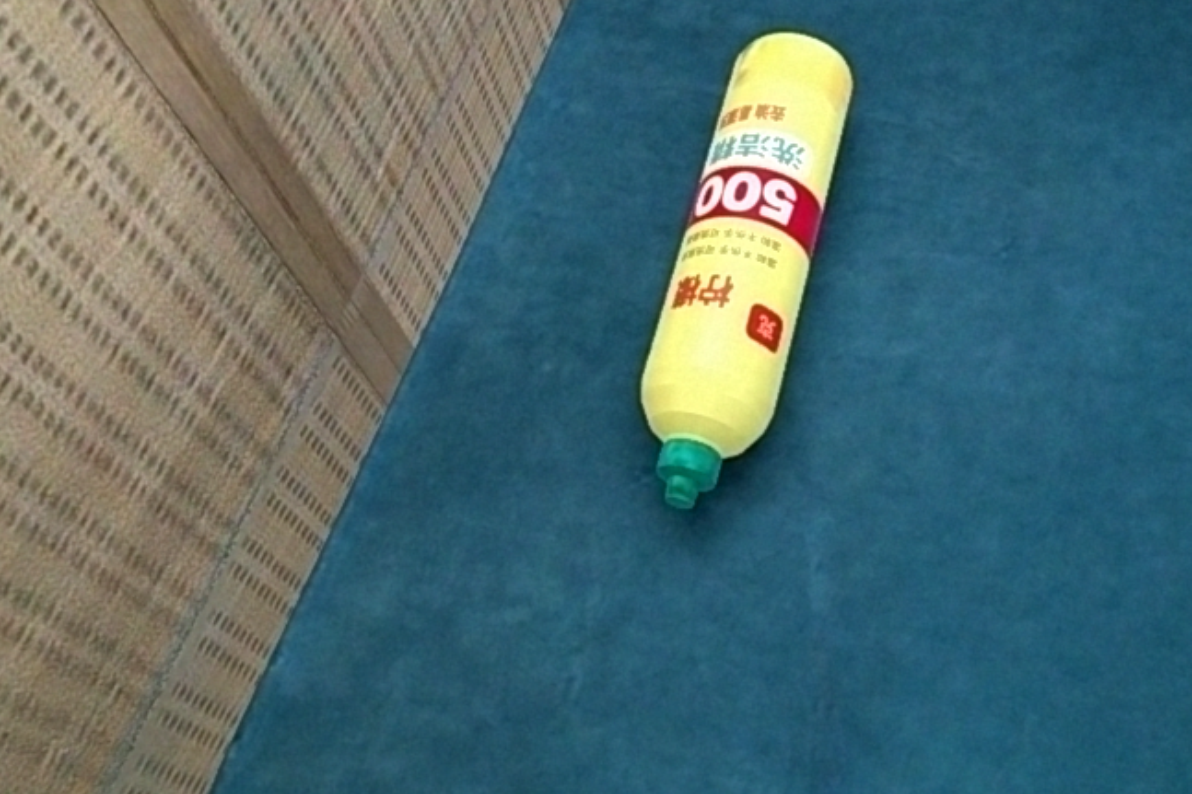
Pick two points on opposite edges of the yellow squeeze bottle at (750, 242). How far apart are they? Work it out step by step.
Actual size ≈ 5.8 cm
Edges: (687, 225), (810, 259)
Size in the image = sqrt((810 - 687)^2 + (259 - 225)^2) = 128 px
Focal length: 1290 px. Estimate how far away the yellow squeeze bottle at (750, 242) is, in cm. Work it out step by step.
Depth = focal length * actual size / size in the image = 1290 * 5.8 / 128 = 58.5 cm
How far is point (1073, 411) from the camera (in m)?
0.558
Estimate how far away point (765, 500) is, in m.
0.565
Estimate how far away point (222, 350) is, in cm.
97.7
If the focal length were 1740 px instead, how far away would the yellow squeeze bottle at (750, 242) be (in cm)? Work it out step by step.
Depth = focal length * actual size / size in the image = 1740 * 5.8 / 128 = 78.8 cm
